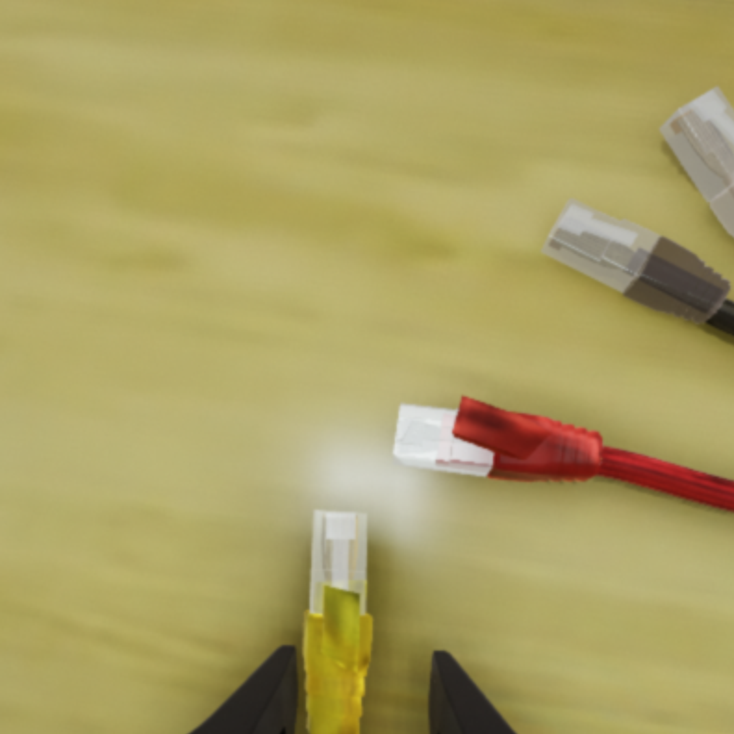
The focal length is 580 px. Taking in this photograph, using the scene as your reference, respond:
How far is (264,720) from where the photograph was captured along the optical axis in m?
0.072

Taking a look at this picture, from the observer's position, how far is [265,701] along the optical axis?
7.5 cm

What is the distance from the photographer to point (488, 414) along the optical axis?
0.121 metres

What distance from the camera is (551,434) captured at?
0.123 meters

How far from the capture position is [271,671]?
8.6 cm

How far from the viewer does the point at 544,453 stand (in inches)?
4.80

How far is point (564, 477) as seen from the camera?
12.3cm

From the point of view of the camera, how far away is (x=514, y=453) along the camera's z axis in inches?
4.77

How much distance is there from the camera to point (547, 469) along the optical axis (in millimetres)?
121
